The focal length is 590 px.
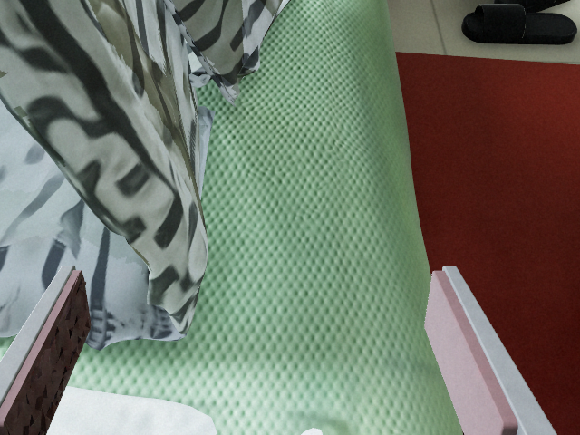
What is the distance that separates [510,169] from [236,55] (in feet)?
1.33

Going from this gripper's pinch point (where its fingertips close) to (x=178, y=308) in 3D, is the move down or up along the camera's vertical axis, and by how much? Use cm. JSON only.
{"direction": "down", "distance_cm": 2.3}

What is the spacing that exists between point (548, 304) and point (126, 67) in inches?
19.86

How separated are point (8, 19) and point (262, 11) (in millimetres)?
329

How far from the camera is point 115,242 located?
1.118 feet

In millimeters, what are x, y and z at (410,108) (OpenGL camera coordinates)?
(158, 143, -784)

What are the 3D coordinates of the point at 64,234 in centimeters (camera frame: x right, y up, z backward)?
(-13.2, -1.0, -34.2)

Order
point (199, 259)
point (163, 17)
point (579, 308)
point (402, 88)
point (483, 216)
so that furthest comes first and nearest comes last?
1. point (402, 88)
2. point (483, 216)
3. point (579, 308)
4. point (163, 17)
5. point (199, 259)

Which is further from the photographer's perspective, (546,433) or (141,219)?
(141,219)

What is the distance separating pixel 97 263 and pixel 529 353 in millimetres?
421

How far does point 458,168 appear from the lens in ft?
2.35

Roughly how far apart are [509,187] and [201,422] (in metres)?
0.51

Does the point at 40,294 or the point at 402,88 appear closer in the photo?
the point at 40,294

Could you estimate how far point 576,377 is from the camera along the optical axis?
553 mm

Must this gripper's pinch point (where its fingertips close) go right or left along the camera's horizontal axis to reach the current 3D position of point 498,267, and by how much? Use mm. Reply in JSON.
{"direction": "right", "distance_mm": 226}

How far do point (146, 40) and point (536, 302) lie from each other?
1.527ft

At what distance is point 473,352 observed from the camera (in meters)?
0.13

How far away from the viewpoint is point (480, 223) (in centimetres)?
66.4

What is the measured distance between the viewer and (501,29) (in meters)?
1.31

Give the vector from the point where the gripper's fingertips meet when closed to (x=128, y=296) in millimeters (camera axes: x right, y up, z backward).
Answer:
(-79, -21, -155)

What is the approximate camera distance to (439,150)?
73.5 cm

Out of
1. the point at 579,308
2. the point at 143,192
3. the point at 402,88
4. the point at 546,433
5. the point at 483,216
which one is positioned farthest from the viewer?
the point at 402,88

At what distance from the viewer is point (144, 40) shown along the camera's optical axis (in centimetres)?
31.6

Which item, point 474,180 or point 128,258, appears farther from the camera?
point 474,180

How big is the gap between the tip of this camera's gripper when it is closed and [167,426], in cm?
17.6

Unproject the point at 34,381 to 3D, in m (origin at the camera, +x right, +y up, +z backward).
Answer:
(-0.054, -0.035, -0.124)

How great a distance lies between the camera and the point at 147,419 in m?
0.31
